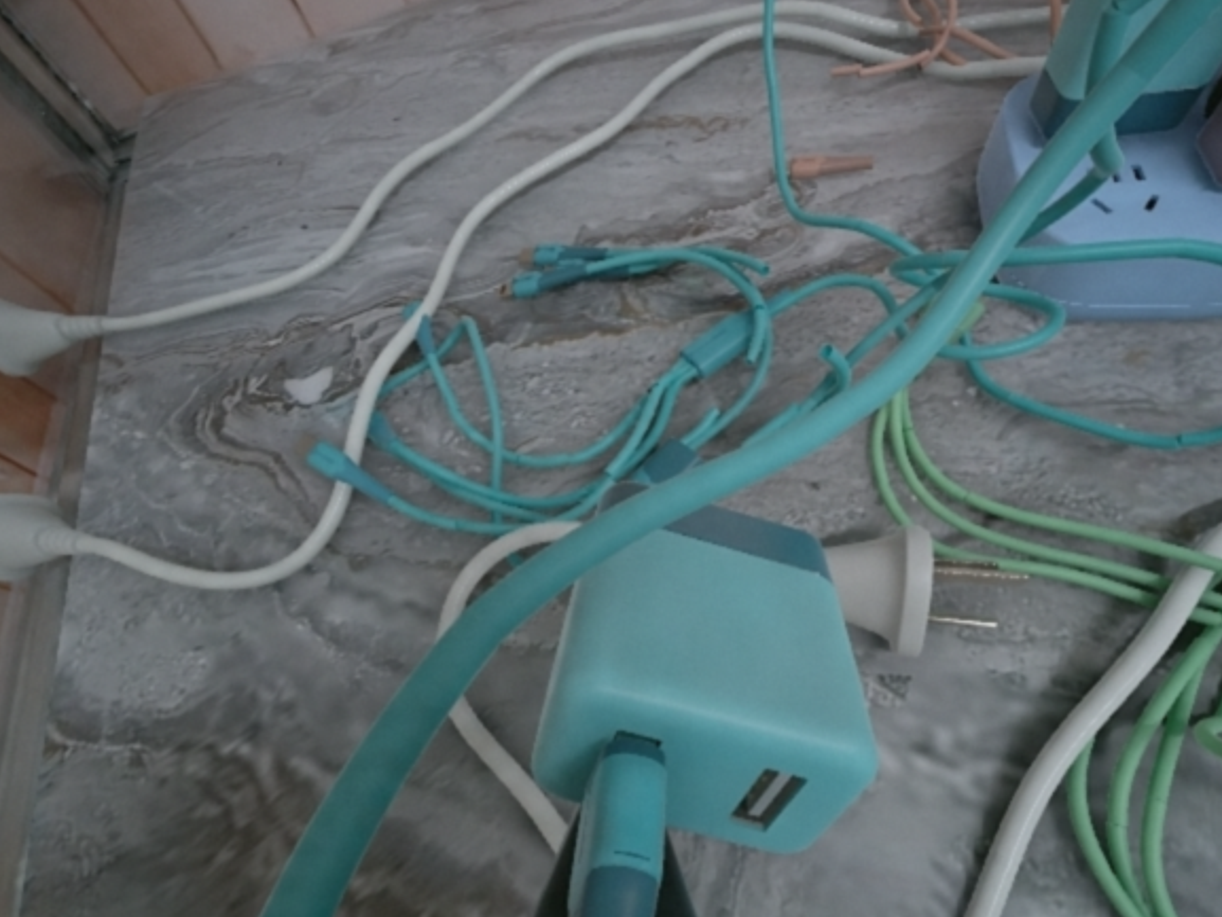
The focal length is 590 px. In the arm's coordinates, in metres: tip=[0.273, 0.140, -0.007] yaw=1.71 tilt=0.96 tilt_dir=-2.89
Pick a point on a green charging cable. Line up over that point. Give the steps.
Green charging cable: at (1178, 693)
Where the gripper would land: (658, 821)
Gap right in the image ≈ 0.125 m
Gap up in the image ≈ 0.031 m
Image right, in the arm's axes = (cos(yaw), sin(yaw)) = (cos(1.71), sin(1.71)) = (-0.139, 0.990)
Image up, in the arm's axes = (-sin(yaw), cos(yaw)) = (-0.990, -0.139)
Move = gap right × image right + gap up × image up = 0.125 × (-0.139, 0.990) + 0.031 × (-0.990, -0.139) = (-0.048, 0.119) m
Target = tip + move = (0.273, 0.140) + (-0.048, 0.119) = (0.225, 0.259) m
Length of the move = √((-0.048)² + 0.119²) = 0.128 m
Lined up before the move (within 0.02 m)? 0.128 ≥ 0.02, so no
